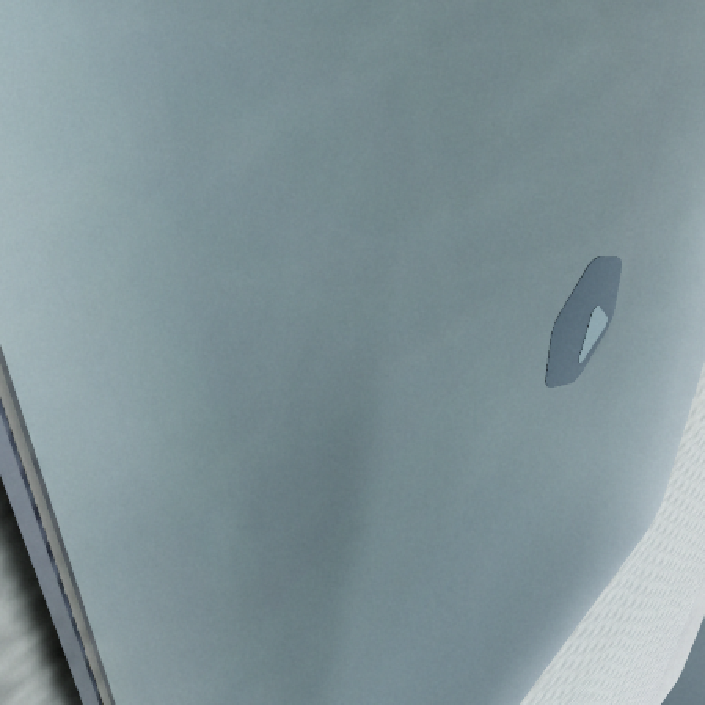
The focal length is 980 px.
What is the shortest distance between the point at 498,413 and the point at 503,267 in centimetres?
3.1

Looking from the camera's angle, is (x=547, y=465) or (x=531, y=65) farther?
(x=547, y=465)

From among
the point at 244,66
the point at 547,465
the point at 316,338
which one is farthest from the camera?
the point at 547,465

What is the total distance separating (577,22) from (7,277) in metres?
0.09

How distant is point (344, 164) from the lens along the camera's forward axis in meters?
0.10

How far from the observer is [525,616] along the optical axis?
22.8 centimetres

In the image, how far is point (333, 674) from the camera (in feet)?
0.50

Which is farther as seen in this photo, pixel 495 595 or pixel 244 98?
pixel 495 595

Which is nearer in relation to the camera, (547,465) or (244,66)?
(244,66)

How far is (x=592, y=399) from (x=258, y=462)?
0.11m

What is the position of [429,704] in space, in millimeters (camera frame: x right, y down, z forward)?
(16, 72, 196)

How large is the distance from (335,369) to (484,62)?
40mm

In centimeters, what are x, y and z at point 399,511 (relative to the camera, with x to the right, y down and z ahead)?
(0.7, 2.4, 14.7)

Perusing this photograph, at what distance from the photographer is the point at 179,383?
9.9 centimetres

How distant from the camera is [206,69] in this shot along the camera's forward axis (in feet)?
0.28

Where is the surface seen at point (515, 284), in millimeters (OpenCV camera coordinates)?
(25, -10, 148)

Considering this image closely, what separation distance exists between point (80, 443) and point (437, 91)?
0.179 ft

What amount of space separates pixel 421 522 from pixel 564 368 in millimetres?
44

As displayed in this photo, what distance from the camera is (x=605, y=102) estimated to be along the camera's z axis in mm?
148

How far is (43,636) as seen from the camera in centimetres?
12.1

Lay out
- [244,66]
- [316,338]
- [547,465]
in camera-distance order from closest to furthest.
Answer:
[244,66] < [316,338] < [547,465]

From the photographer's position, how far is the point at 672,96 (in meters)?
0.17

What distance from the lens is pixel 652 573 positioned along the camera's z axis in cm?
42.2
